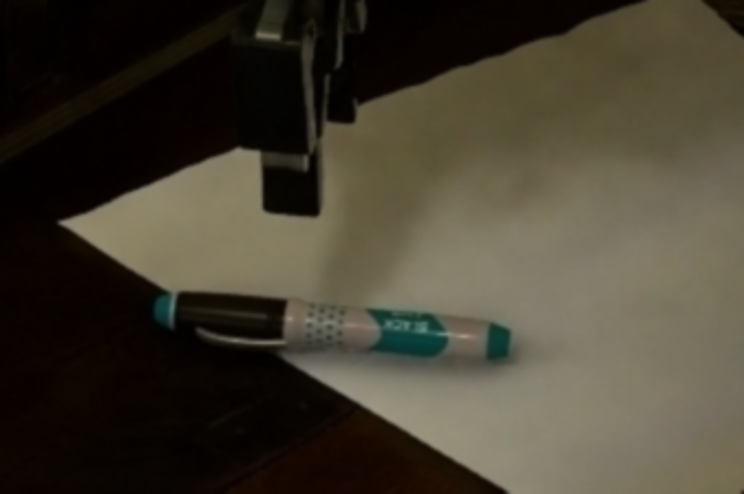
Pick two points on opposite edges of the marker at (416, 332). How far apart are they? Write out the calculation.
Physical size ≈ 8.7 cm
Endpoints: (285, 322), (511, 340)
Apparent size = √((511 − 285)² + (340 − 322)²) = 227 px
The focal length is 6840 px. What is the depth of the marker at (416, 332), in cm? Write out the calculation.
Depth = focal length × physical size ÷ apparent size = 6840 × 8.7 ÷ 227 = 262.1 cm
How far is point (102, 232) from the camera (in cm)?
271.6
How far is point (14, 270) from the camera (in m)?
2.70
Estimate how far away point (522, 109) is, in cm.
277.1
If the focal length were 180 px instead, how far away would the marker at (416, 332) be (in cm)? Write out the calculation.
Depth = focal length × physical size ÷ apparent size = 180 × 8.7 ÷ 227 = 6.9 cm
